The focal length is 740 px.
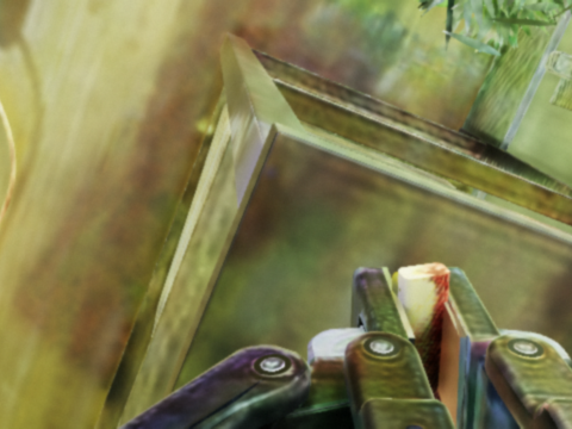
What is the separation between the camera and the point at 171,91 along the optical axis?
930 millimetres

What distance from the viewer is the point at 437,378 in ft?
0.502

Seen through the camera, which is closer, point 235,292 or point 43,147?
point 235,292

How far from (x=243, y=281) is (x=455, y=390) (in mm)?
79

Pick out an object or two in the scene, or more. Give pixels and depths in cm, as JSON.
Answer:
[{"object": "small bushy plant", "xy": [503, 17], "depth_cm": 56.4}]

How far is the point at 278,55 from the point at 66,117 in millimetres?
275

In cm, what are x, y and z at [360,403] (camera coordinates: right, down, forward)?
(1.1, 2.7, 10.7)

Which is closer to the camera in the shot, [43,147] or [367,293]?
[367,293]

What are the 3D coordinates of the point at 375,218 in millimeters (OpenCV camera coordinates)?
(24, 1, 201)

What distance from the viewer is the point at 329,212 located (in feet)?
0.653

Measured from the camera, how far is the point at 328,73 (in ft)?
3.088

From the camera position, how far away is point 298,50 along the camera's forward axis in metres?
0.930

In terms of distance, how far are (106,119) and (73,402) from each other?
1.316ft

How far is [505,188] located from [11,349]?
0.722 meters

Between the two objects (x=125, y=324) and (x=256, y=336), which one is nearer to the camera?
(x=256, y=336)

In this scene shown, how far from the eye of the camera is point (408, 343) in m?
0.123

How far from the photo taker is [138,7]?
0.898 meters

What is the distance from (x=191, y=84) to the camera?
929 mm
